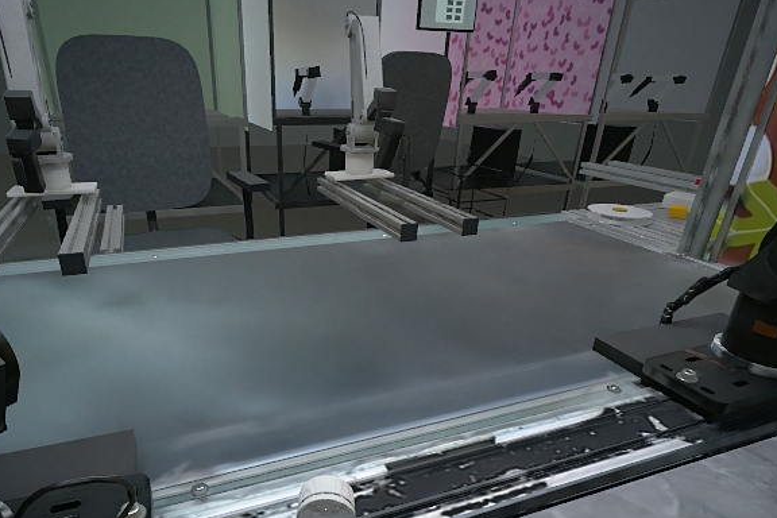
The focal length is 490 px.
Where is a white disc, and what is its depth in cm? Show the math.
Location: (641, 215)
Edge pixels: (591, 211), (647, 218)
Size in the image = sqrt((647 - 591)^2 + (218 - 211)^2) = 56 px
Real size: about 11.1 cm
Distance from the camera = focal length * real size / size in the image = 490 * 11.1 / 56 = 97.1 cm
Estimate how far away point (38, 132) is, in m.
0.71
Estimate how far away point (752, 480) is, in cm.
33.6
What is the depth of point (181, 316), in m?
0.54
